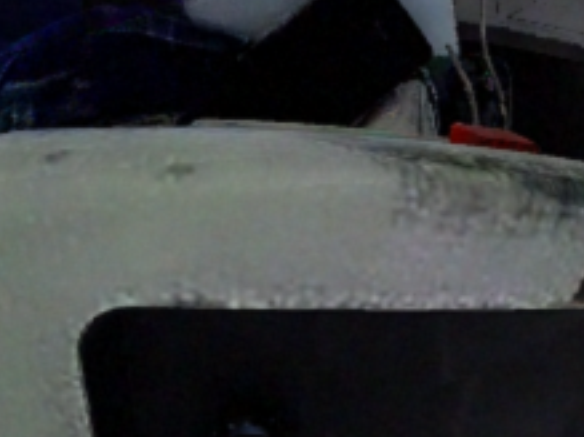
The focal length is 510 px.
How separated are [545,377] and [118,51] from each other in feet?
0.872

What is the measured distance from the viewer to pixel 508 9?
1.679 feet

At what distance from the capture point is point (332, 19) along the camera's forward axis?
295 millimetres

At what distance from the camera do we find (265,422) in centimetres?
11.0

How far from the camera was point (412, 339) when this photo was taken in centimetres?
11.0

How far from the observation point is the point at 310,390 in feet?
0.364

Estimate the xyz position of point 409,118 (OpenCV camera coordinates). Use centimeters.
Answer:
(7.2, -6.2, 30.3)

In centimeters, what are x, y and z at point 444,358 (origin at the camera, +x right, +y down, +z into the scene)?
(3.6, 3.2, 11.2)

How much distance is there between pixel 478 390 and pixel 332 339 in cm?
4.2

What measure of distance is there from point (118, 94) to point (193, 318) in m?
0.207

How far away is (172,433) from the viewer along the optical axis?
11.1cm

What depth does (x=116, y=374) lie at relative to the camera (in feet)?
0.328

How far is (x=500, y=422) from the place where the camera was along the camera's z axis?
120 millimetres

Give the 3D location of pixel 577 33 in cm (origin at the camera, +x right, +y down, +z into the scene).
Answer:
(34.5, -23.0, 52.5)

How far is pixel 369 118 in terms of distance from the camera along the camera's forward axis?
30.1cm

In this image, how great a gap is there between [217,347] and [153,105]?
21.3 centimetres
